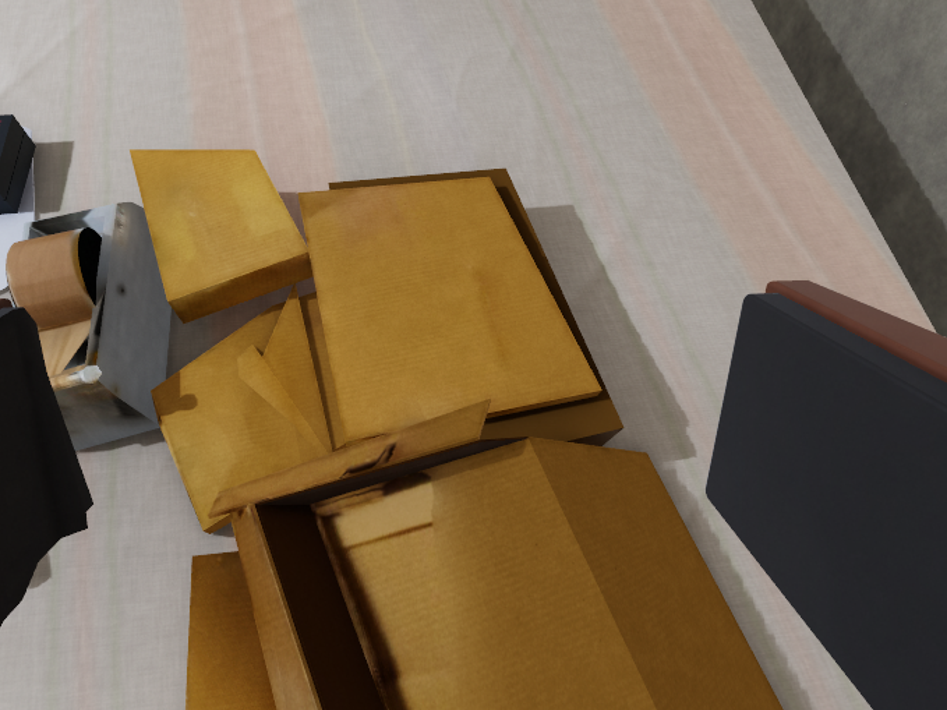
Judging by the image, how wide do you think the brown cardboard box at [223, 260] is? roughly 11.5 centimeters
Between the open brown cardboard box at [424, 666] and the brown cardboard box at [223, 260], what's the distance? roughly 33.6 centimeters
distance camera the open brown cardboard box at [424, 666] roughly 33.4 centimeters
